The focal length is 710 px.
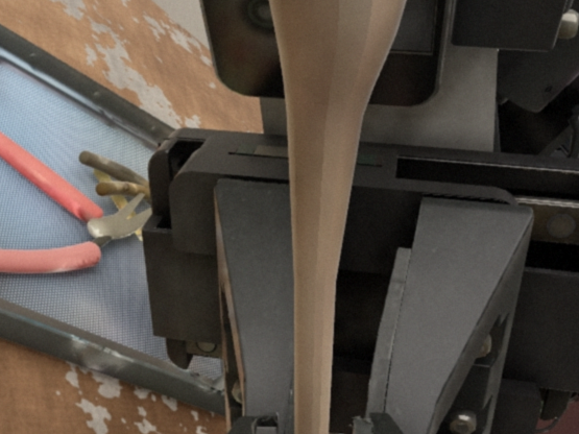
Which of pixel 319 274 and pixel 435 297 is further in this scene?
pixel 435 297

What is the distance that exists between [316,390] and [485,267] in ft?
0.184

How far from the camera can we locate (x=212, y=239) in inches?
6.02

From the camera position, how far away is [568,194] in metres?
0.152

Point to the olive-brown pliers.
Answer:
[125, 186]

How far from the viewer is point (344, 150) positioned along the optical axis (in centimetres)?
6.2

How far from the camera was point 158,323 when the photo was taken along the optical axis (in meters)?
0.174

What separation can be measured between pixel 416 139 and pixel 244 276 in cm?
5.8

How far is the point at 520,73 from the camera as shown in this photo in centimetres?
20.2

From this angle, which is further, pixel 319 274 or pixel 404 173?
pixel 404 173

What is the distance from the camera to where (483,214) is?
131 mm

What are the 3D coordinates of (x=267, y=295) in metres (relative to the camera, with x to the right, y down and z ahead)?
(-0.004, 0.013, 0.122)

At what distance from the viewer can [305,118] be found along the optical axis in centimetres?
6.0

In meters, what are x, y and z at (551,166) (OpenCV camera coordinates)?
(0.056, -0.011, 0.152)

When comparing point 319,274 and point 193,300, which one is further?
point 193,300

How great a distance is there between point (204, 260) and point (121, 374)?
269 mm

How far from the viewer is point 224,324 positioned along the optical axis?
147 mm

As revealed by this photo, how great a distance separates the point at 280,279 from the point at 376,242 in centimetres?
3.0
